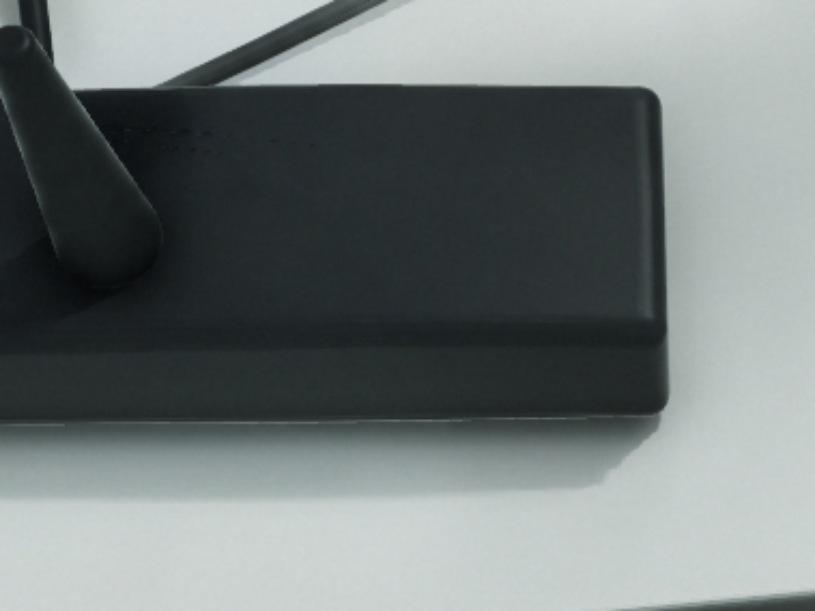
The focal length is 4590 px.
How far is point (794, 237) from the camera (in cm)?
84.2
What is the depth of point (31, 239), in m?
0.81
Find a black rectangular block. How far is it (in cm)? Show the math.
Pixel: (493, 203)
Opposite edges: (241, 86), (243, 423)
Apparent span = sqrt((243 - 241)^2 + (423 - 86)^2) = 337 px
True span ≈ 6.0 cm
Depth = focal length * true span / apparent span = 4590 * 6.0 / 337 = 81.7 cm
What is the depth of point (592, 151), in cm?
81.3
